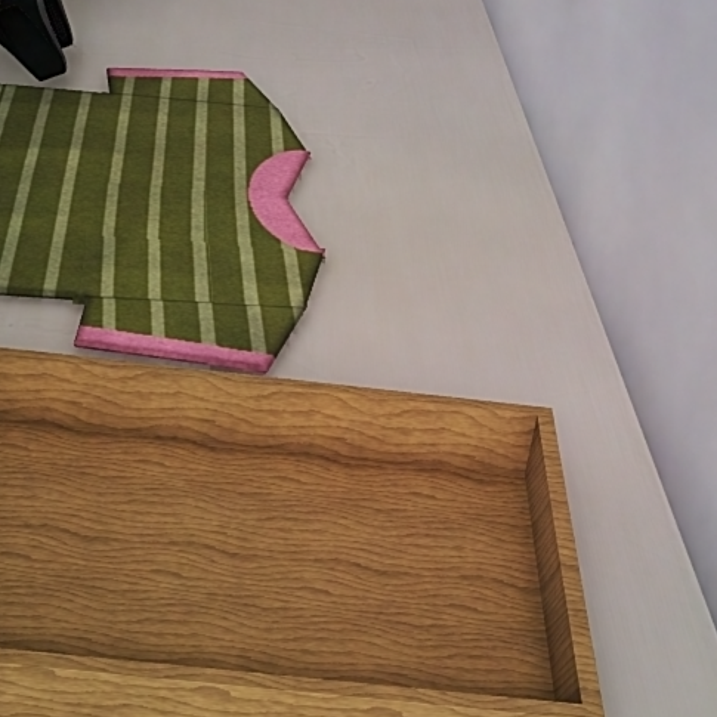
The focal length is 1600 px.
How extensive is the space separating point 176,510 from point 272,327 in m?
0.177

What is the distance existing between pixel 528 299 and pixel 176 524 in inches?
12.51

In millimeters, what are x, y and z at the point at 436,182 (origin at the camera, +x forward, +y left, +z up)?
(1082, -53, 119)

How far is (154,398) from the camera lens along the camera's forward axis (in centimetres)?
76.5

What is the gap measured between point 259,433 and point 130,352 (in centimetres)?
10.5

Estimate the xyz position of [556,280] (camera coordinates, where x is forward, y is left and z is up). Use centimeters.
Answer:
(98.0, -12.1, 4.8)

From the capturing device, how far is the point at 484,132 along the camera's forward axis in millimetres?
1169

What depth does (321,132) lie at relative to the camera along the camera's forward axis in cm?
113.1

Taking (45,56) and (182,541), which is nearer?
(182,541)

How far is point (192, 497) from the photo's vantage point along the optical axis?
0.736m

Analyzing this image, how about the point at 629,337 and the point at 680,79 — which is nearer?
the point at 680,79

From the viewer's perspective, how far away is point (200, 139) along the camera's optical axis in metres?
1.081

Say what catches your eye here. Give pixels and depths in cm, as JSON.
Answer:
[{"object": "box", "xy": [113, 577], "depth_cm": 68.1}, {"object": "shirt", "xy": [170, 151], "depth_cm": 105.9}]

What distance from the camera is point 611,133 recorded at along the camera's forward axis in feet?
3.137

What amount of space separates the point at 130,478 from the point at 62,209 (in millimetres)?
277

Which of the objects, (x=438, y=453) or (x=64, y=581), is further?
(x=438, y=453)

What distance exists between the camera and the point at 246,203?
3.301 ft

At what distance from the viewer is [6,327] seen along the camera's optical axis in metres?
0.853
